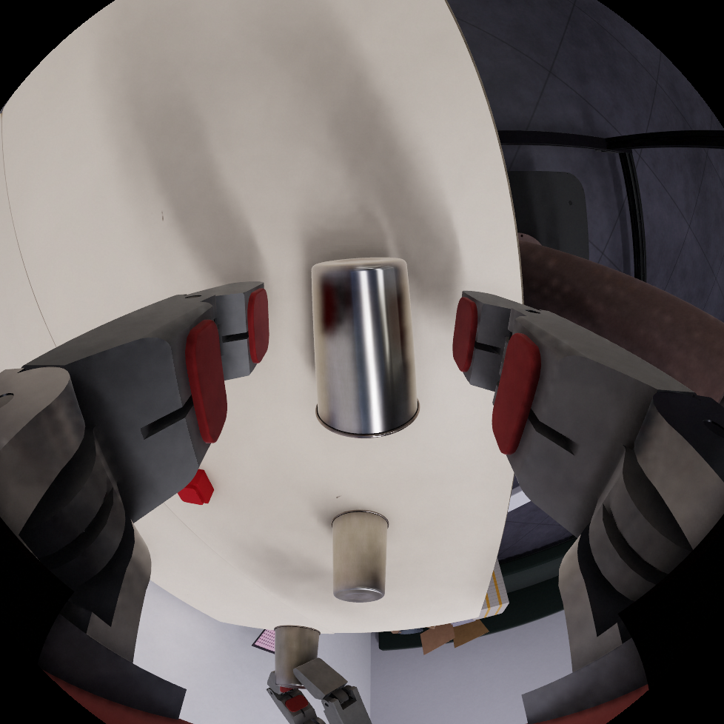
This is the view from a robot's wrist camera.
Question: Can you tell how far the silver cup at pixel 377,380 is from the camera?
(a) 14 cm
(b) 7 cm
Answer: a

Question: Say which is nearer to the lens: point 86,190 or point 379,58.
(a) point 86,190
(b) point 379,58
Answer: b

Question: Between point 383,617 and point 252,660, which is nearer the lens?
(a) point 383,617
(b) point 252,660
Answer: a

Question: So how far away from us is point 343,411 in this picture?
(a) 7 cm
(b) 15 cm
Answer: b

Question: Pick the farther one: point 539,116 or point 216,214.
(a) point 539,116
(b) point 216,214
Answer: a

